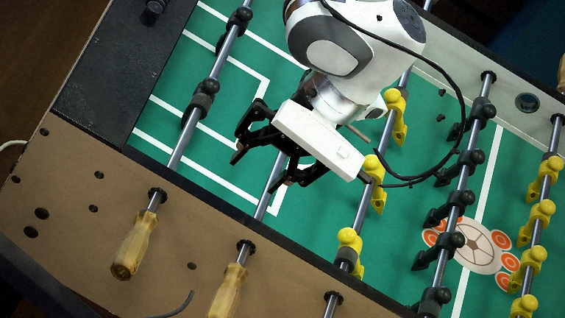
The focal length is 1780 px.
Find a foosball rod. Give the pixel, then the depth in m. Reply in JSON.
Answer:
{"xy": [196, 112], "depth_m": 2.703}

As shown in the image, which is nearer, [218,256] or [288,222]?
[218,256]

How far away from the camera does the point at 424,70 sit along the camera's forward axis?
10.454 feet

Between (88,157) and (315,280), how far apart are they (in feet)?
1.22

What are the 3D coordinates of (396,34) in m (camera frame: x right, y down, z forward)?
(0.146, -0.158, 2.273)

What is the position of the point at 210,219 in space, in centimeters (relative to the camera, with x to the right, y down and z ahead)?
(-10.4, 8.7, 256.2)

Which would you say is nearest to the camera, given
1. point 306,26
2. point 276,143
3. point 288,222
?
point 306,26

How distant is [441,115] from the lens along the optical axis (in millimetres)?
2297

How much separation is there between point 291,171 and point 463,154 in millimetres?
577

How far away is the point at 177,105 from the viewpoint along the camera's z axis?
9.261 ft

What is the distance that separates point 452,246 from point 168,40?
1.792ft

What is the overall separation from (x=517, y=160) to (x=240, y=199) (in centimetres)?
64.4

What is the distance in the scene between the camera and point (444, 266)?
275.4 centimetres

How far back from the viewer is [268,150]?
9.384 feet

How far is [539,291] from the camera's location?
2.96 metres

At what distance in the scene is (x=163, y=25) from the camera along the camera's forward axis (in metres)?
2.75

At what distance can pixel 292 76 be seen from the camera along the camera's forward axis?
301.5cm

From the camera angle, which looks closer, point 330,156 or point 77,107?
point 330,156
